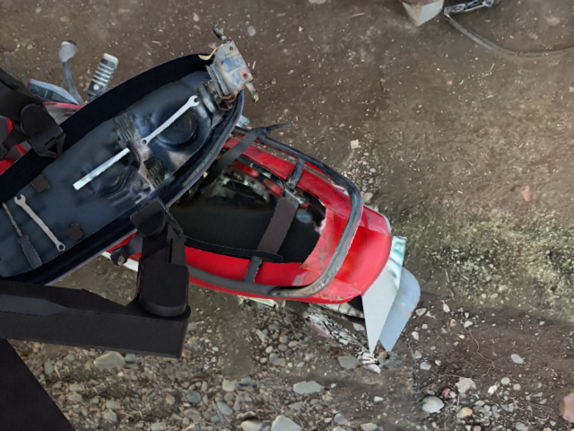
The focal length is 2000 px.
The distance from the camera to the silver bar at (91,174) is 13.0 ft.
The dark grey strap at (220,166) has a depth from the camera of 13.0 ft.
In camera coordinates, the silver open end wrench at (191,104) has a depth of 13.0 ft.
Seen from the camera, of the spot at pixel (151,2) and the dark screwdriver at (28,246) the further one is the spot at pixel (151,2).
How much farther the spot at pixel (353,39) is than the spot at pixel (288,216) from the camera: 3.3 ft.
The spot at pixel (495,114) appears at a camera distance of 15.8 ft.
